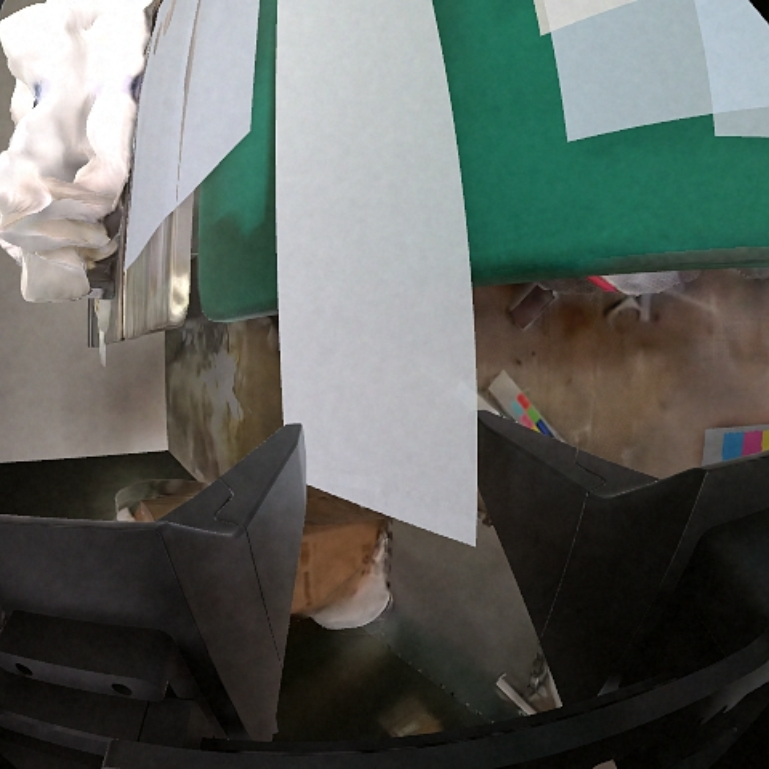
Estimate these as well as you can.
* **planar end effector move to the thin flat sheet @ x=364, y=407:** Left by 4 millimetres, up by 0 millimetres.
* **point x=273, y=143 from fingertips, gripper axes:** Left by 38 millimetres, up by 83 millimetres, forward by 106 millimetres.
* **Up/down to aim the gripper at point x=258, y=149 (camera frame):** Up.
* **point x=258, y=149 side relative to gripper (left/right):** Left.
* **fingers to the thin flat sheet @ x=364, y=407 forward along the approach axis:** 17 millimetres.
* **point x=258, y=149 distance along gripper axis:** 120 millimetres.
